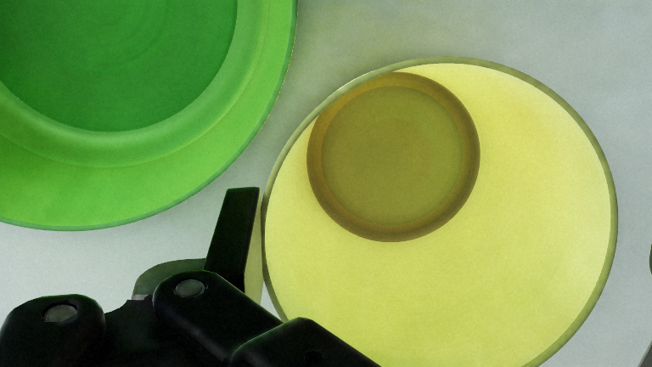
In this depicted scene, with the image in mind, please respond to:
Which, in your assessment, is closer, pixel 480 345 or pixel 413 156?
pixel 480 345

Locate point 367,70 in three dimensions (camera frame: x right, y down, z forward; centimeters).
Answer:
(1.3, -3.5, 23.2)

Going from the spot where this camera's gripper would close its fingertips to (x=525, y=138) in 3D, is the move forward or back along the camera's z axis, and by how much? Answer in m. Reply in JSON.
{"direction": "forward", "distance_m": 0.024}

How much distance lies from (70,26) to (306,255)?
0.332 ft

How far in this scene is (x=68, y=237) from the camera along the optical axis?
9.52 inches

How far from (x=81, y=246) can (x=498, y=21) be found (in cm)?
15.3

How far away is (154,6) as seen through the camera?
223mm

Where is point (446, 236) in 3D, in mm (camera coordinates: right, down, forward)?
(38, 17, 233)

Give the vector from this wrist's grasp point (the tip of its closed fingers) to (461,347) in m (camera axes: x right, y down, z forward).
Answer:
(0.005, 0.037, 0.011)

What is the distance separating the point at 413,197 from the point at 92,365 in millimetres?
149

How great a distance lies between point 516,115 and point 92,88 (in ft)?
0.419

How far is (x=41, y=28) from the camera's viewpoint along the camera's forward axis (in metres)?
0.223

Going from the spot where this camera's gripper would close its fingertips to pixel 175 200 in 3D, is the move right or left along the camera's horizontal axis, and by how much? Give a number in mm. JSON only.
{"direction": "left", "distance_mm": 68}

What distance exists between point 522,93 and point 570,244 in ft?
0.125

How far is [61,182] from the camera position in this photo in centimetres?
21.6

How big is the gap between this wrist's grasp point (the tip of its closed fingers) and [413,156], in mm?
66

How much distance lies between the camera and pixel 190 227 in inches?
9.54

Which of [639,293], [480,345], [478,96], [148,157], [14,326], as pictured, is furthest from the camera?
[639,293]

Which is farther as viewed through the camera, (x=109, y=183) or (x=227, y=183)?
(x=227, y=183)

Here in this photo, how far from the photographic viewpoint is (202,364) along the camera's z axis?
113mm

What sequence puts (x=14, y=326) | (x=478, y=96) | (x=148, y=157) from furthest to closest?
1. (x=148, y=157)
2. (x=478, y=96)
3. (x=14, y=326)

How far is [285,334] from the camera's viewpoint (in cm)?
9.6

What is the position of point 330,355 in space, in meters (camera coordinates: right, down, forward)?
(0.001, 0.021, 0.092)

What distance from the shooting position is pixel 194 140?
22.6 cm

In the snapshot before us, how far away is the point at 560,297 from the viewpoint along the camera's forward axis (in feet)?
0.568

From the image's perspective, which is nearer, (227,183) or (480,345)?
(480,345)
